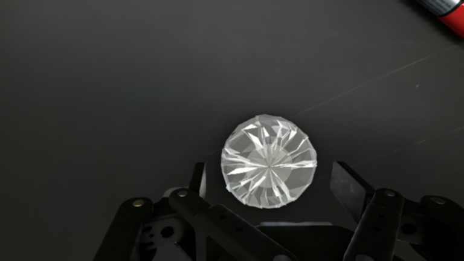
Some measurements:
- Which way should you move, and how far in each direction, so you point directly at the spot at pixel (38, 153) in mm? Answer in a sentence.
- Move the gripper 176 mm to the left and 3 mm up.
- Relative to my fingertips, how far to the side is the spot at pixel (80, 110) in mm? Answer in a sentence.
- My estimate is 138 mm to the left.
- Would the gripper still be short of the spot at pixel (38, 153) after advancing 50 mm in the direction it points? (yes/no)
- No
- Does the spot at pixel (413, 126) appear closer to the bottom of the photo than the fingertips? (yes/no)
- No.
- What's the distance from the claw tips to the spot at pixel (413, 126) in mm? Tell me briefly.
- approx 124 mm
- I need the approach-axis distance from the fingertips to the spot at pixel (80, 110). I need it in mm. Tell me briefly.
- 22 mm along the approach axis.
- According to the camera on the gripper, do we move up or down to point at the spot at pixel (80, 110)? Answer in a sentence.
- I'd say up.
